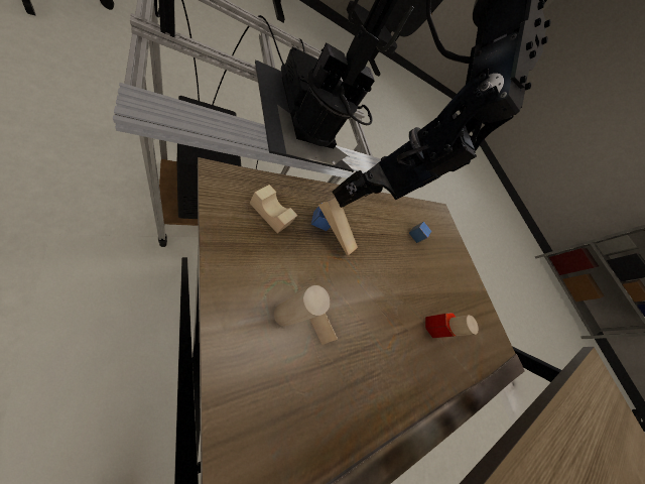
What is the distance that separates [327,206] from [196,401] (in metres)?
0.439

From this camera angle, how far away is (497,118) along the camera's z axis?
0.627ft

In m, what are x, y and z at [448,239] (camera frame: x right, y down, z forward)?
(0.327, -0.007, 0.578)

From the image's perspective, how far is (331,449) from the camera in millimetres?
252

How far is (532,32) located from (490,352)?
0.529m

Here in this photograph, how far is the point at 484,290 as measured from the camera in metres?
0.560

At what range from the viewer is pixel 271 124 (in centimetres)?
40.9

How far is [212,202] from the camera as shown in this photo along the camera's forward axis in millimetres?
303

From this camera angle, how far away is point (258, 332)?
10.42 inches

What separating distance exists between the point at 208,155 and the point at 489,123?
635 mm

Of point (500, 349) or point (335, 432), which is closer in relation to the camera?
point (335, 432)

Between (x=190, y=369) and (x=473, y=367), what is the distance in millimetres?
500

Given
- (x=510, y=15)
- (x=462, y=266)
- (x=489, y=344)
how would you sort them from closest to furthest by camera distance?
(x=510, y=15), (x=489, y=344), (x=462, y=266)

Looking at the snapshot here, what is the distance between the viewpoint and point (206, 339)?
23.7cm

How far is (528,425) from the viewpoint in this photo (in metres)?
0.238

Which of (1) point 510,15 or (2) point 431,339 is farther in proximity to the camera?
(2) point 431,339

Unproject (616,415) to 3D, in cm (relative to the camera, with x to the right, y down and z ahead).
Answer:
(45.3, 26.8, 34.4)
